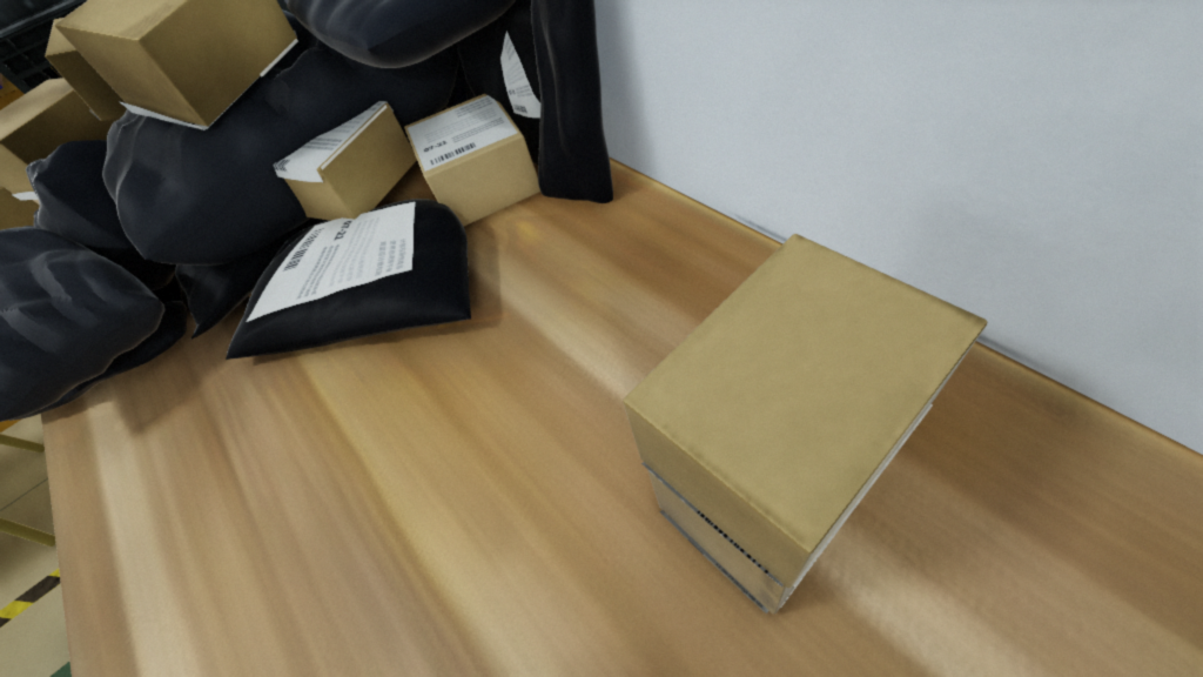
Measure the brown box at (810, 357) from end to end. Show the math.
Physical size ≈ 13.9 cm
Edge pixels: (694, 512), (877, 270)
Size in the image = sqrt((877 - 694)^2 + (512 - 270)^2) = 303 px
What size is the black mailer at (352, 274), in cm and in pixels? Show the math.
Physical size ≈ 21.1 cm
Edge pixels: (251, 293), (467, 254)
Size in the image = sqrt((467 - 251)^2 + (293 - 254)^2) = 219 px
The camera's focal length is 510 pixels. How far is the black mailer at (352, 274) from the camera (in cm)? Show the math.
Depth = focal length * physical size / size in the image = 510 * 21.1 / 219 = 49.1 cm
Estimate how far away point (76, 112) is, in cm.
56.0
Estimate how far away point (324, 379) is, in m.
0.447
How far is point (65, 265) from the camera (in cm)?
42.9
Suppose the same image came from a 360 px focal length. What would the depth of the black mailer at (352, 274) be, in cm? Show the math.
Depth = focal length * physical size / size in the image = 360 * 21.1 / 219 = 34.7 cm
